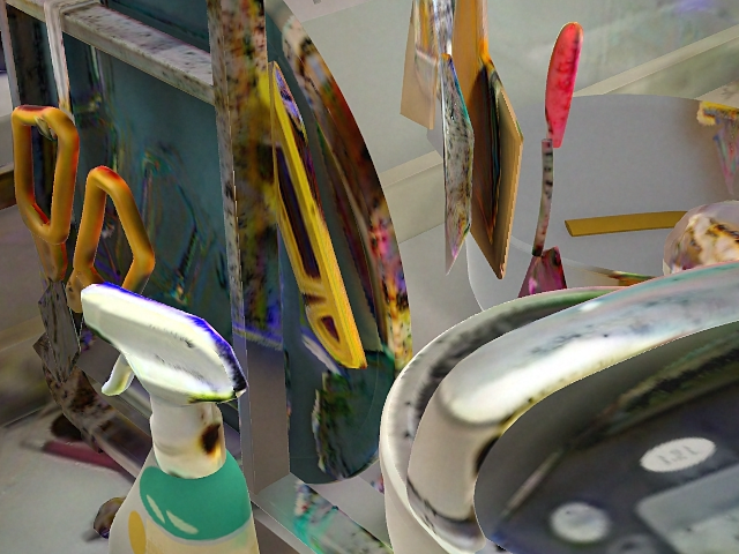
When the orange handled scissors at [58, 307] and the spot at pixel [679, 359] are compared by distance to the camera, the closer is the spot at pixel [679, 359].
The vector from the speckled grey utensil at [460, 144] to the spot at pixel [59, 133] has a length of 20 cm.
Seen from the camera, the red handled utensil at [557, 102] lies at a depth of 67 cm.
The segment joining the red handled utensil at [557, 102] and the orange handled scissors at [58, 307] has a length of 29 cm.
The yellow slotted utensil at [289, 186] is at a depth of 59 cm.
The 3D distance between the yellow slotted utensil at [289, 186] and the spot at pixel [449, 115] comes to 8 cm.
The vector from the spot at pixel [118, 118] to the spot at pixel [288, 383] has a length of 16 cm.
